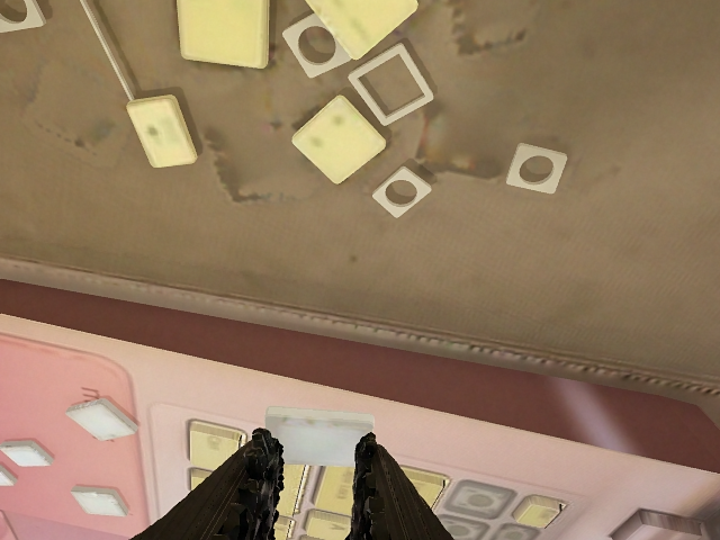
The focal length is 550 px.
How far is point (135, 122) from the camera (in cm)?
10.9
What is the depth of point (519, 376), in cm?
15.1
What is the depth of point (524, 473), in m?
0.145
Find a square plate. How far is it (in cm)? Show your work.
Location: (424, 186)
Edges: (383, 207), (418, 176)
Span in pixels = √((418 - 383)² + (207 - 176)²) = 47 px
True span ≈ 1.0 cm
Distance from the camera = focal length × true span / span in pixels = 550 × 1.0 / 47 = 11.7 cm
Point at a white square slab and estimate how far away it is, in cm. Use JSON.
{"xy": [297, 428], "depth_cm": 8.6}
